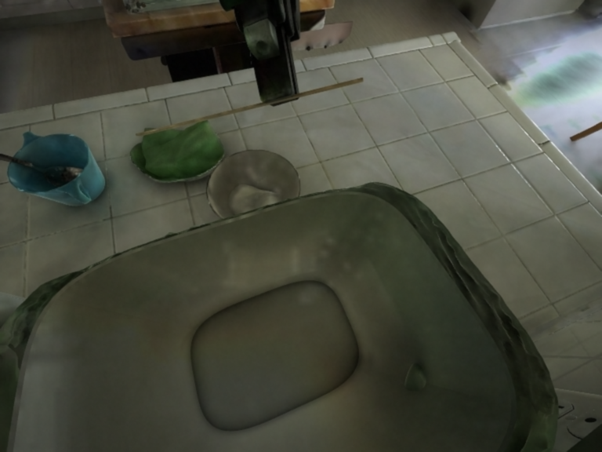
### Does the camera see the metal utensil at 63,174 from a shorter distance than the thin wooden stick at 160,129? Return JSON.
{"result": false}

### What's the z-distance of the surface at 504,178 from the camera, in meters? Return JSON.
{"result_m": 0.469}

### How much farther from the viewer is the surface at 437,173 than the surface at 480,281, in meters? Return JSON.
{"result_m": 0.300}

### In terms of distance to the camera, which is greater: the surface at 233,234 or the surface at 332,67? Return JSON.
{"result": "surface at 332,67"}

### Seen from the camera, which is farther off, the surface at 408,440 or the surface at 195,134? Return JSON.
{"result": "surface at 195,134"}

